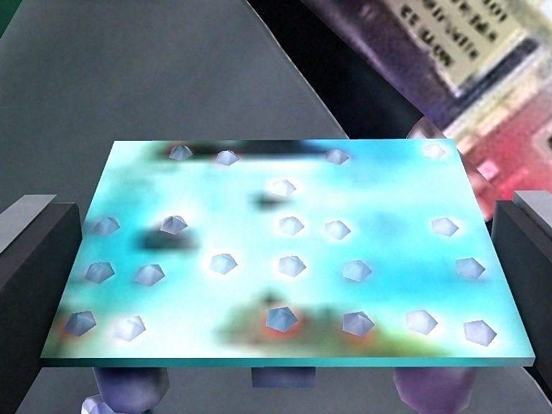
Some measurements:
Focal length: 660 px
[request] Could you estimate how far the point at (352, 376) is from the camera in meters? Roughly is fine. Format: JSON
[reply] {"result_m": 0.17}
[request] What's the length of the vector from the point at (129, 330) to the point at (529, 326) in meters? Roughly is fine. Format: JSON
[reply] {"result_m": 0.04}
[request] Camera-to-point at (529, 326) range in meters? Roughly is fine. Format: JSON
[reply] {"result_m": 0.07}
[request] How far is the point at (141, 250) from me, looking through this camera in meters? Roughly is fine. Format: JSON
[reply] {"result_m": 0.08}
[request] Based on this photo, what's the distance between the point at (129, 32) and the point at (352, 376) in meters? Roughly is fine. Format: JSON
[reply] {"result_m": 0.14}
